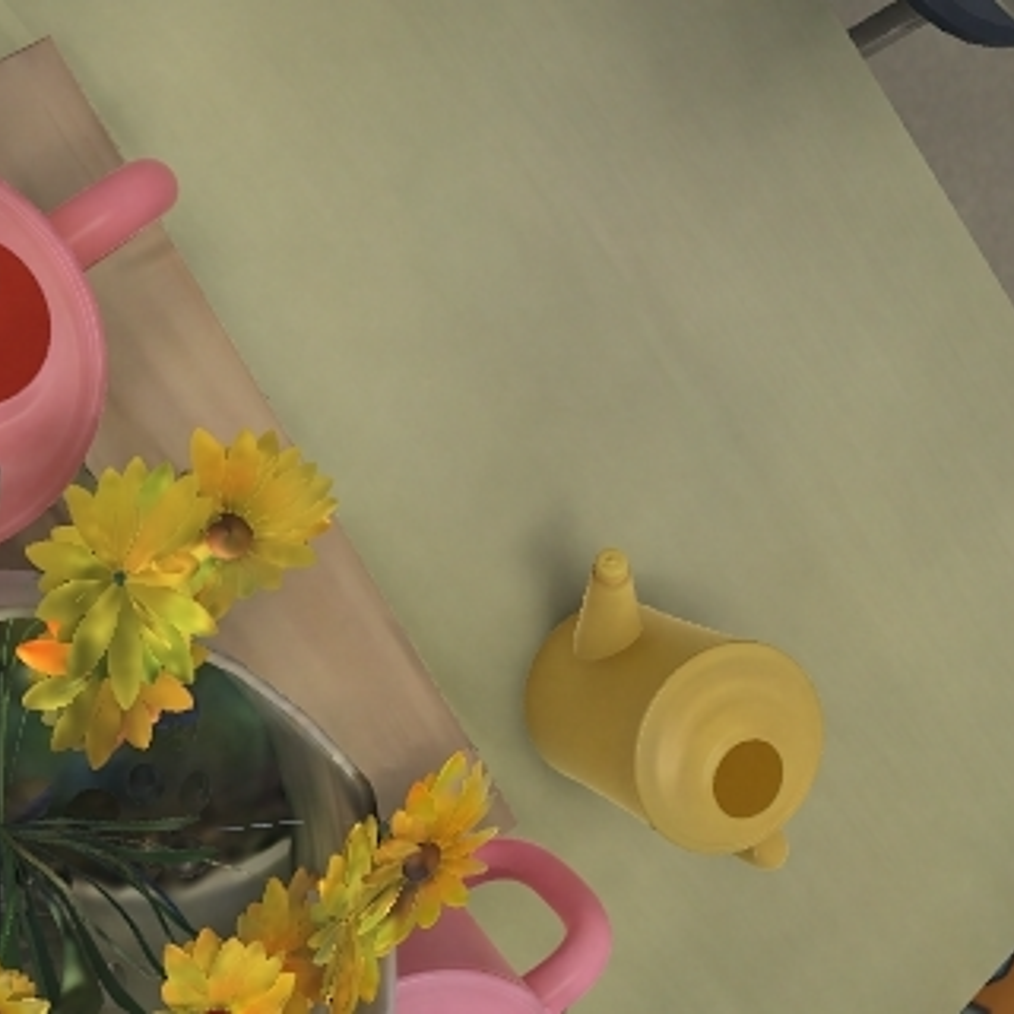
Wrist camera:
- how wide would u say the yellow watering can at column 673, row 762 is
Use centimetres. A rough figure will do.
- 9cm
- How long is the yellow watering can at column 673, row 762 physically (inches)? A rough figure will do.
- 6in
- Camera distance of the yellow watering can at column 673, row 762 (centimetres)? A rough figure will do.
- 51cm
